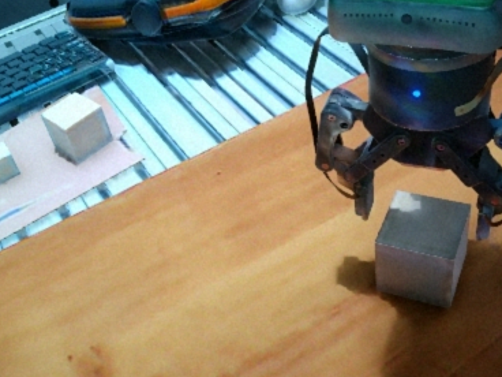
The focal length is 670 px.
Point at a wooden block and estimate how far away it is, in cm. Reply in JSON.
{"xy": [81, 131], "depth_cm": 71.1}
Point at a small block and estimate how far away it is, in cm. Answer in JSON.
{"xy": [437, 247], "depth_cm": 49.0}
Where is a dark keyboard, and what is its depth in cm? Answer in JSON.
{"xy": [66, 67], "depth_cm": 84.9}
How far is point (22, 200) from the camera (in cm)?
70.0
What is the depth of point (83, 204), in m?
0.684
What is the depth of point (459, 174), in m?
0.440
